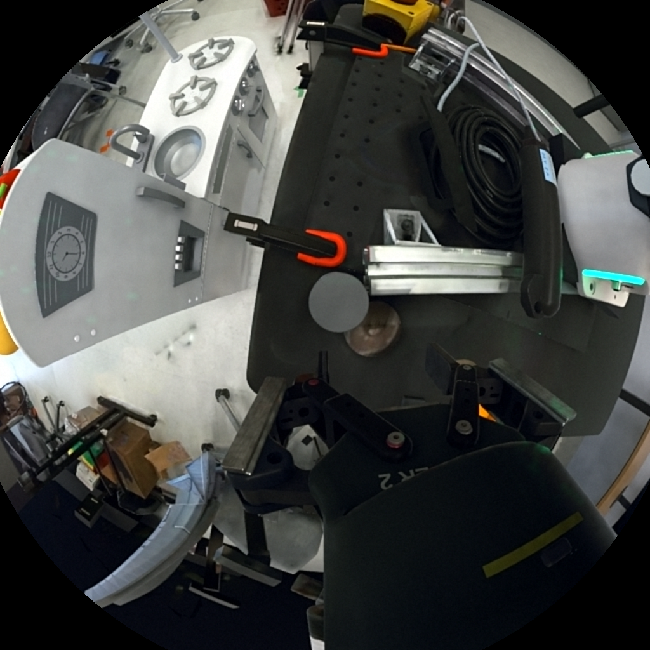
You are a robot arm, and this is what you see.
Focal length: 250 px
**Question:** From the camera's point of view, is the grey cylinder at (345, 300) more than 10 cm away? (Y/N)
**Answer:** Y

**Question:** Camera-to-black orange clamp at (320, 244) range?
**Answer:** 19.8 cm

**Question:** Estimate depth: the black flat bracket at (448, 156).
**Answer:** 15.5 cm

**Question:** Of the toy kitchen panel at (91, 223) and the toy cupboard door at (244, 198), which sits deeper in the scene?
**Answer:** the toy cupboard door

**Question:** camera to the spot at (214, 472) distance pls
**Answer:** 58.7 cm

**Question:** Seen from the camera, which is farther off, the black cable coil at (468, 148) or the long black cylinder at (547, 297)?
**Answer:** the black cable coil

